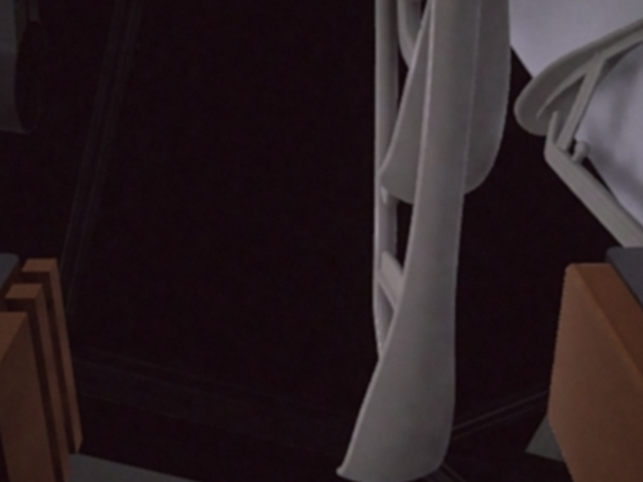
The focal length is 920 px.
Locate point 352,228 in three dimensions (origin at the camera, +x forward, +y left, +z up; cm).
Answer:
(169.5, -5.8, 2.2)

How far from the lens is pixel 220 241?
1.699m

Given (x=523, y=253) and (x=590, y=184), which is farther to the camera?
(x=523, y=253)

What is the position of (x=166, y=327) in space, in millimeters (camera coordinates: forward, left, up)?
(1797, 303, -168)

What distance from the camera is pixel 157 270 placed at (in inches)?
67.85

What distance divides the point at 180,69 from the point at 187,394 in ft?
1.791

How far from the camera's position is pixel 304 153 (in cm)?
163.9

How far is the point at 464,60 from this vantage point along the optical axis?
0.712 feet

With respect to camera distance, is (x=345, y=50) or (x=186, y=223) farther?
(x=186, y=223)

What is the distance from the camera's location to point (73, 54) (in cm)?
154.7

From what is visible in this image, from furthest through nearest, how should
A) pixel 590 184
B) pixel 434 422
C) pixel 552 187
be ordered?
1. pixel 552 187
2. pixel 590 184
3. pixel 434 422

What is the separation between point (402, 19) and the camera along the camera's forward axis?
0.286 metres

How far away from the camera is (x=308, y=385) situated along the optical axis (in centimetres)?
188.6

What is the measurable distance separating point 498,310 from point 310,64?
59.7 centimetres

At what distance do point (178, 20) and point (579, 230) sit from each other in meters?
0.812

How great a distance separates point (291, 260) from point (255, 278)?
0.269 ft

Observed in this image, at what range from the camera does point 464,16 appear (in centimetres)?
21.4
